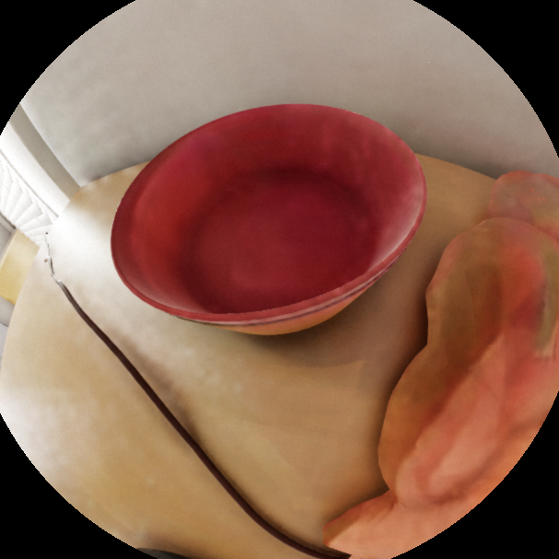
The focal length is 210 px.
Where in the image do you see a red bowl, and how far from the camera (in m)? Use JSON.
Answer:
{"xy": [259, 202], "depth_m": 0.117}

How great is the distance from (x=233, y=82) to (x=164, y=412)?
0.812 feet

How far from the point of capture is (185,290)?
88 millimetres

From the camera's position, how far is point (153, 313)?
104 millimetres

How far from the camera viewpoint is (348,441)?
6.4 cm

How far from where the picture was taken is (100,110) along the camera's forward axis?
14.3 cm

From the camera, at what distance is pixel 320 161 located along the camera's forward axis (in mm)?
110

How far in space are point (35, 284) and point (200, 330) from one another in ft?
1.022

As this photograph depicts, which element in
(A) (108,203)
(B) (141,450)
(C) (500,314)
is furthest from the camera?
(A) (108,203)

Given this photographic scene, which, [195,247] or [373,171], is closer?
[373,171]

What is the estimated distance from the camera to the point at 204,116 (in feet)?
0.553

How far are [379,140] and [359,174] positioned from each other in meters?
0.024

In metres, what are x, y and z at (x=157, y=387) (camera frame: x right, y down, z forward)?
(-0.061, 0.054, 0.084)

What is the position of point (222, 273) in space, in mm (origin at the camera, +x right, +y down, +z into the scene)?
(-27, -3, 98)

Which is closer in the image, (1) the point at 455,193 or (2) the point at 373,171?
(2) the point at 373,171

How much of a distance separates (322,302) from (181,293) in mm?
66

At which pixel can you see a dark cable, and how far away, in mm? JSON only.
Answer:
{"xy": [243, 503], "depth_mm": 52}

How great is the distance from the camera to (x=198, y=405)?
0.259 ft

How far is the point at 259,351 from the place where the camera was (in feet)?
0.288
